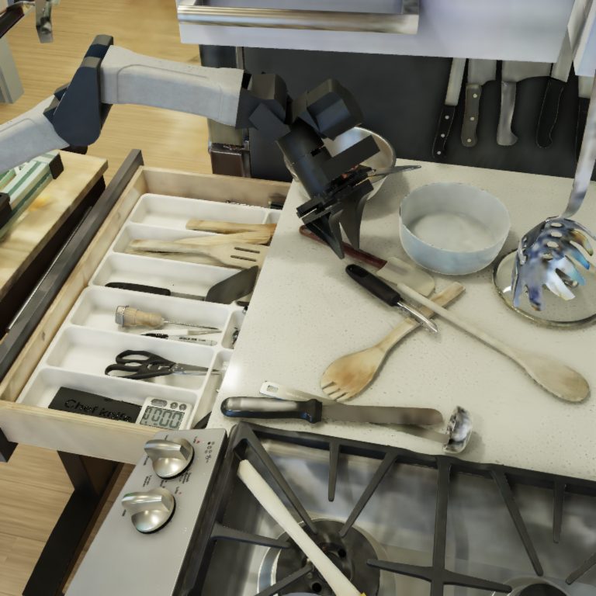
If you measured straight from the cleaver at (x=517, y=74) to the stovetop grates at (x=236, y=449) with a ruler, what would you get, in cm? I get 77.8 centimetres.
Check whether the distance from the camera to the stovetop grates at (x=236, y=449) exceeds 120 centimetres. Nope
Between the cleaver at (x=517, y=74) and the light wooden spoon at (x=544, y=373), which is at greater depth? The cleaver is more distant.
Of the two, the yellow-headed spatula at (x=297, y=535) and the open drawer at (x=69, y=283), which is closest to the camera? The closer one is the yellow-headed spatula.
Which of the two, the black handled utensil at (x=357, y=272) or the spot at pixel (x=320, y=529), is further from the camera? The black handled utensil at (x=357, y=272) sits farther back.
